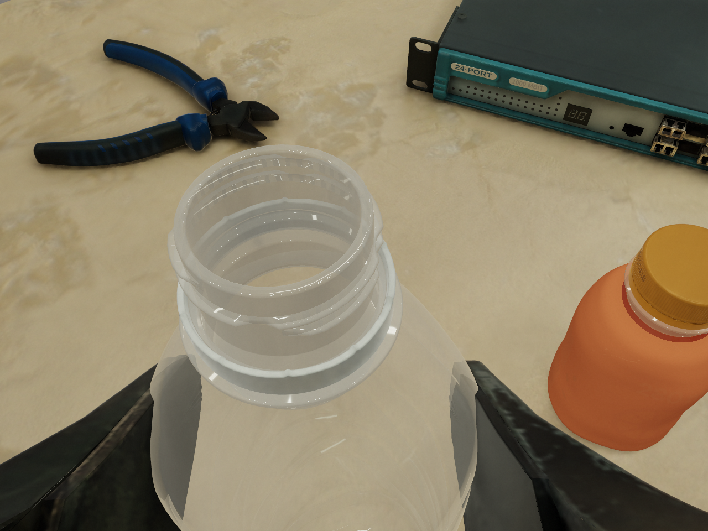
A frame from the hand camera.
Measured from the camera, the closer of the clear bottle at column 270, row 344 and the point at column 15, row 385 is the clear bottle at column 270, row 344.
The nearer to the camera, of the orange bottle at column 631, row 357 and the point at column 316, row 35, is the orange bottle at column 631, row 357.
Straight-line distance, the orange bottle at column 631, row 357 to the clear bottle at column 270, row 344: 232 millimetres.
Ranking the point at column 549, row 267 and the point at column 126, row 131 by depth, the farther comes out as the point at column 126, row 131.
